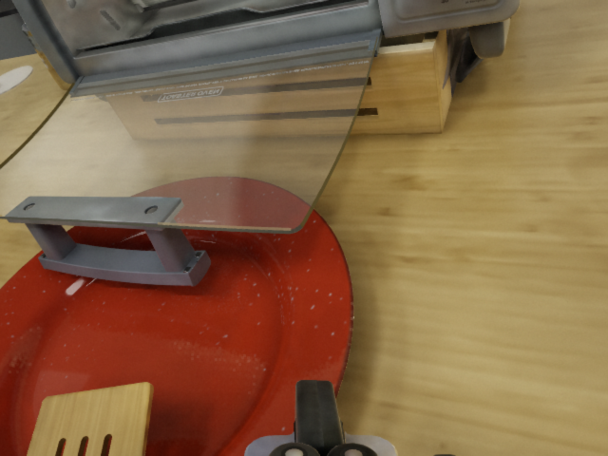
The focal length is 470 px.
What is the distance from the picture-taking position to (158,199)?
10.19 inches

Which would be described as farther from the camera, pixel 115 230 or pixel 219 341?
pixel 115 230

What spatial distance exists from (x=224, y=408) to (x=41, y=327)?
0.506 feet

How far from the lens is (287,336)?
24.2cm

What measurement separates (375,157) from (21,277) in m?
0.265

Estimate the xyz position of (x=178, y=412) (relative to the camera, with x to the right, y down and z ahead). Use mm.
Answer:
(-65, 95, 241)

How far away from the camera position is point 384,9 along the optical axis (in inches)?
11.45

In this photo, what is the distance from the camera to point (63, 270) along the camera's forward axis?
1.029ft

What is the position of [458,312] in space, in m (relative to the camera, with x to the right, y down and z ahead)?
(0.078, 0.042, 0.238)

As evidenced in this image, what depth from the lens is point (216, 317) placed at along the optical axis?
0.277 metres

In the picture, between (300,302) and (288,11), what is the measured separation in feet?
0.703

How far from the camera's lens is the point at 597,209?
25.7cm

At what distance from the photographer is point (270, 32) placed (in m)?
0.334

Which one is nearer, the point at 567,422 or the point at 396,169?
the point at 567,422

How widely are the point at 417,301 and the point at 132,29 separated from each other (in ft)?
1.332

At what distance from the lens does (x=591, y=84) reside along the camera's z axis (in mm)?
328

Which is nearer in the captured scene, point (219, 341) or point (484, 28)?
point (219, 341)
